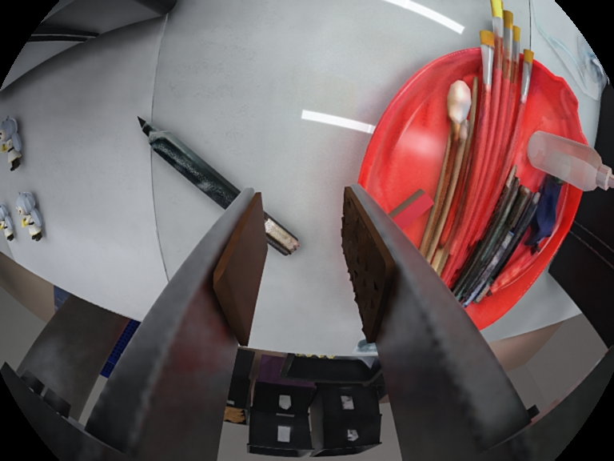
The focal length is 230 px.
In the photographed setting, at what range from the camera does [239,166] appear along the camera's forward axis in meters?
0.138

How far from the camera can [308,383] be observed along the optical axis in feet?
4.421

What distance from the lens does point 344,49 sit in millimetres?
105

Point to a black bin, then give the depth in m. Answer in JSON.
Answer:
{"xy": [292, 439], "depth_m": 0.974}

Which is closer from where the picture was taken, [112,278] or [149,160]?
[149,160]

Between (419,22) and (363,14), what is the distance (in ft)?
0.122

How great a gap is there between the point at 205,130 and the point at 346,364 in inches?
30.62

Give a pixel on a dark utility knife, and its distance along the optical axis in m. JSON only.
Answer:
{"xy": [227, 192], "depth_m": 0.136}

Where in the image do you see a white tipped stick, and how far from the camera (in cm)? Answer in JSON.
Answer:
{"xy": [463, 101], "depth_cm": 10.1}

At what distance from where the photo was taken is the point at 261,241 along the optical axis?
0.079m

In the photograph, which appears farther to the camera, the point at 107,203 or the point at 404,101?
the point at 107,203

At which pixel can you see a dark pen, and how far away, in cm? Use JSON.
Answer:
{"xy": [509, 185], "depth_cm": 13.4}

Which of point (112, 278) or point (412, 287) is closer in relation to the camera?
point (412, 287)

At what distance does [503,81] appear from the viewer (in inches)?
3.56

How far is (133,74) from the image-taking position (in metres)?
0.100

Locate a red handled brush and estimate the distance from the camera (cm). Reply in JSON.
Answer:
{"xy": [474, 218], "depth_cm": 14.4}

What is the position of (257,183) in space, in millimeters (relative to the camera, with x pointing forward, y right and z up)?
(144, -32, 30)

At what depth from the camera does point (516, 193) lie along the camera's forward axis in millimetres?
136

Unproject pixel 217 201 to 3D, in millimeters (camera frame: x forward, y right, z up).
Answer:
(139, -57, 18)

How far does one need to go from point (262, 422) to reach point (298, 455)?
0.555 m

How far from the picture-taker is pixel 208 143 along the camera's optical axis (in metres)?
0.130

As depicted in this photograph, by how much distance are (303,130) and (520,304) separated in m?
0.370
